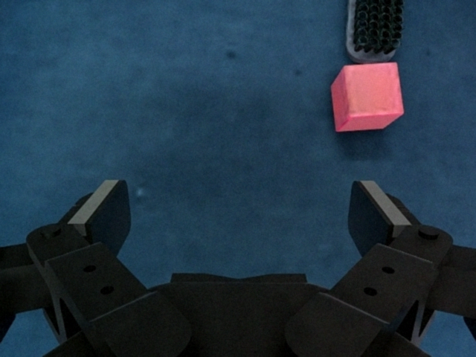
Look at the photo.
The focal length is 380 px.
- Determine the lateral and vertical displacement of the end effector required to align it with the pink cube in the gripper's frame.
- Right 8.2 centimetres, up 1.6 centimetres.
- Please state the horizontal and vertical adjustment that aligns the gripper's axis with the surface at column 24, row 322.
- Left 14.8 centimetres, down 12.6 centimetres.
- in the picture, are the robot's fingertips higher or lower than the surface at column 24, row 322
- Higher.
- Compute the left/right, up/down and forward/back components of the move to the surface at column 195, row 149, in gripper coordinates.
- Left 3.2 centimetres, down 2.1 centimetres, forward 13.0 centimetres.
